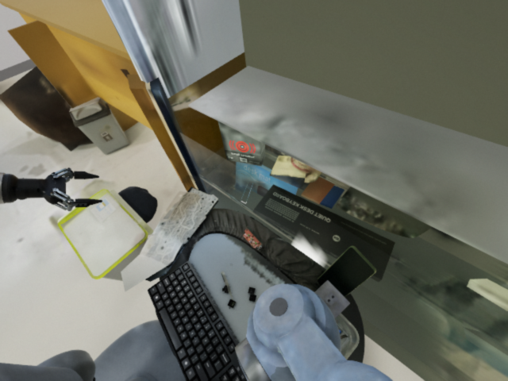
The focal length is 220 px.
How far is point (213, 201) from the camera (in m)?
0.786
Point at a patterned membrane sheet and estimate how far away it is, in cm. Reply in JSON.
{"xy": [167, 236], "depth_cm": 71.7}
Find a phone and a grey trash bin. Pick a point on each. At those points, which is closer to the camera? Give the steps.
Phone: pixel (346, 270), depth ≈ 53.0 cm
Grey trash bin: pixel (90, 121), depth ≈ 146.9 cm
Depths: 53.0 < 146.9
Closer: phone
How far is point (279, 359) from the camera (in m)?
0.197
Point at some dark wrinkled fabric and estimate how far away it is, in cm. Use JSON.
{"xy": [232, 226], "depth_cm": 73.2}
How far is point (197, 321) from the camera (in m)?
0.570
